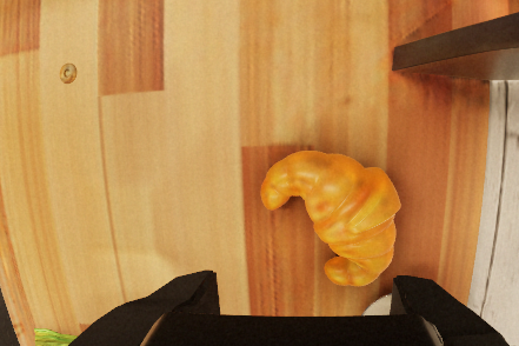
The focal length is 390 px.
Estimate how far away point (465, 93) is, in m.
0.15
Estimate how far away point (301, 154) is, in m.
0.14
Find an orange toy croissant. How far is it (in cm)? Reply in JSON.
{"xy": [372, 203], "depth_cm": 13.4}
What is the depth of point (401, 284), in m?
0.10
